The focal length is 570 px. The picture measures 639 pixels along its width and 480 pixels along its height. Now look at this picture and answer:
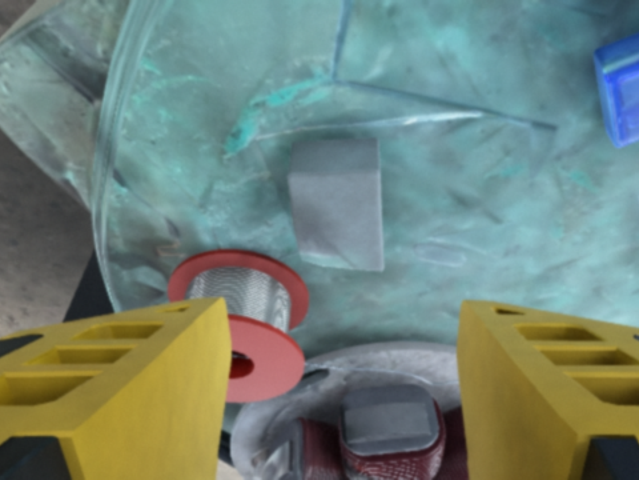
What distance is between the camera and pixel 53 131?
0.568 ft

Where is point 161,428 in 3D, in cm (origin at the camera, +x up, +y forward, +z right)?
(-2.4, 7.3, -2.0)

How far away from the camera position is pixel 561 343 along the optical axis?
75 millimetres

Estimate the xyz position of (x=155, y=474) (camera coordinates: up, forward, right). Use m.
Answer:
(-0.028, 0.070, -0.020)

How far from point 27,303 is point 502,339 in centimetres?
103.3

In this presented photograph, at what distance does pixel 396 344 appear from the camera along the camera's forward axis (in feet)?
0.67

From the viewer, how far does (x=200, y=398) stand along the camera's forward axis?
0.303 ft

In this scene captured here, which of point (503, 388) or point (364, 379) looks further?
point (364, 379)

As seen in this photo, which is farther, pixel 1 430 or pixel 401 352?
pixel 401 352

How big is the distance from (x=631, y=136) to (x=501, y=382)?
8.4cm

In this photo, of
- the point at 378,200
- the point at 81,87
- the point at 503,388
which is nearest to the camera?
the point at 503,388

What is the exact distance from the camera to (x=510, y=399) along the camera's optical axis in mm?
69

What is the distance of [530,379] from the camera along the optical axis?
0.06m

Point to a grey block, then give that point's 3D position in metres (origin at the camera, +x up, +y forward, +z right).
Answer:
[350,202], at (0.009, 0.141, 0.008)

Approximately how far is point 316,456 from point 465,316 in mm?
119

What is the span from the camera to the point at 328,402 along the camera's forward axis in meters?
0.22

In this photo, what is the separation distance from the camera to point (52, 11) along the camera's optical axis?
0.484 feet

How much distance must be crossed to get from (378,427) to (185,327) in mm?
126
